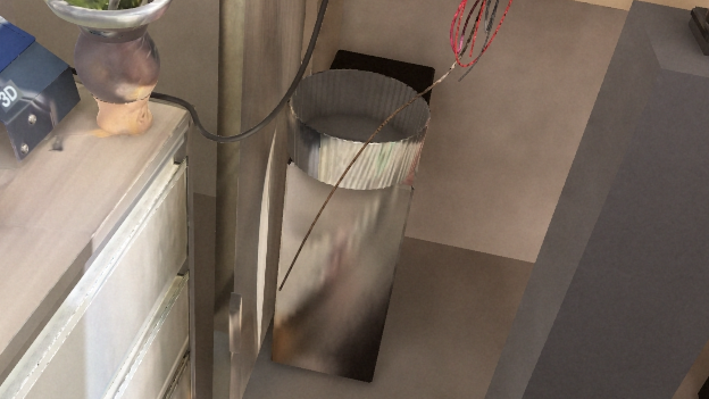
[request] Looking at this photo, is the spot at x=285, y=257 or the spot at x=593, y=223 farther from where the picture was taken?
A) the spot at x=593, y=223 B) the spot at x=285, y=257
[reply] B
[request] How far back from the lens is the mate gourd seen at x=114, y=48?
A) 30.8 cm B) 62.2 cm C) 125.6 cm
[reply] B
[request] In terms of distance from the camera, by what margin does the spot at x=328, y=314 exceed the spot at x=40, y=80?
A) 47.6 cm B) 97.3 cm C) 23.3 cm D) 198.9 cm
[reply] A
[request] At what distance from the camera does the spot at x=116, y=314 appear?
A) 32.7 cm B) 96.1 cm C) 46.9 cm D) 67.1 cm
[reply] D
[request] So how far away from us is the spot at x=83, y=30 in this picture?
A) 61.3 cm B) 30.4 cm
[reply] A
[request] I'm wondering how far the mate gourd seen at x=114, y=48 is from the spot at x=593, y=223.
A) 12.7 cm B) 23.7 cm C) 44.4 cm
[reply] C
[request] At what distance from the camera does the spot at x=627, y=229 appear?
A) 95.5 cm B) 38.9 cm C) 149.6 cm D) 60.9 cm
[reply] D
